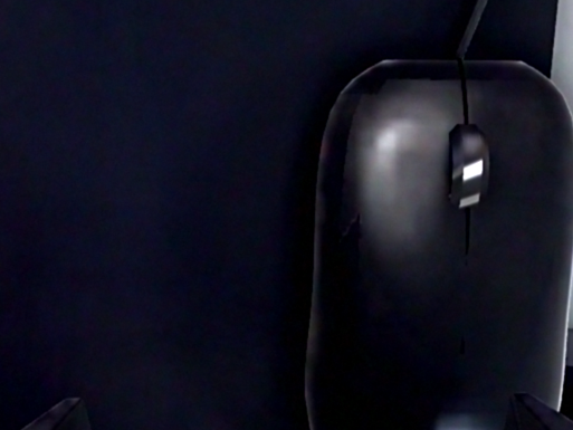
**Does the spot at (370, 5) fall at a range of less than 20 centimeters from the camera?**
Yes

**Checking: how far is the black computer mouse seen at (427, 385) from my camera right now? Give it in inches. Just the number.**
5.3

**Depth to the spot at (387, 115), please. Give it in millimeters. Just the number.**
143

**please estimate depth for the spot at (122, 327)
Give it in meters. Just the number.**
0.173

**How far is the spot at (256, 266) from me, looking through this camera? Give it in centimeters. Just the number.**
17.0

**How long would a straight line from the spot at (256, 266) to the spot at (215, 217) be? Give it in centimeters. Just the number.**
1.6

